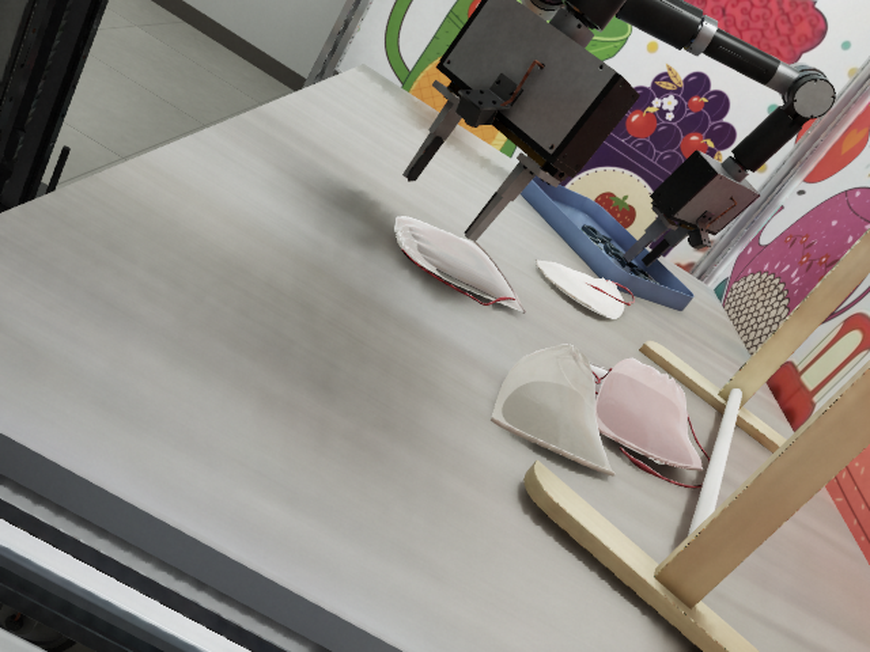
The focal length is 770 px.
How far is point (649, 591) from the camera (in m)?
0.45
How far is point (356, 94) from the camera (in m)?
1.09
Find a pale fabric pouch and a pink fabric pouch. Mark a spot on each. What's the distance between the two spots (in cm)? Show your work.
Pale fabric pouch: at (446, 254), depth ≈ 69.8 cm
Pink fabric pouch: at (651, 405), depth ≈ 65.5 cm
Offset across the image ≈ 21.7 cm
Depth offset = 69.8 - 65.5 = 4.3 cm
Distance = sqrt(offset across the image^2 + depth offset^2) = sqrt(21.7^2 + 4.3^2) = 22.1 cm
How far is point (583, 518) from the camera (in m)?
0.47
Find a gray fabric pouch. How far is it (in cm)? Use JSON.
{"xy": [564, 408], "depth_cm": 57.4}
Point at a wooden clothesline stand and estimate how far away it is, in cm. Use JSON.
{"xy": [774, 482], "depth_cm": 42.4}
